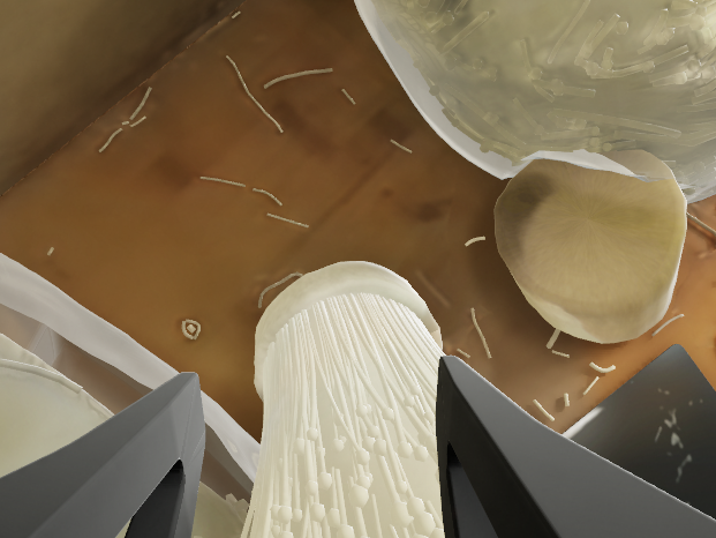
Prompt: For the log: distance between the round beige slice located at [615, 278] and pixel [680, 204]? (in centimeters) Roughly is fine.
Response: About 4 cm

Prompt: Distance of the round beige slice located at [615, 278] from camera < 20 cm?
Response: No

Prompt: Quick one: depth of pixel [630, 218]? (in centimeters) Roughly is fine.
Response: About 30 cm

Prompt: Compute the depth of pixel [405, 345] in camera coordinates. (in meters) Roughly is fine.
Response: About 0.22 m

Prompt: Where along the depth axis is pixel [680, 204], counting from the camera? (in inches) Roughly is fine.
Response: About 12 in

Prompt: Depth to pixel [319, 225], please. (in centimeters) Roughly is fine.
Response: About 34 cm

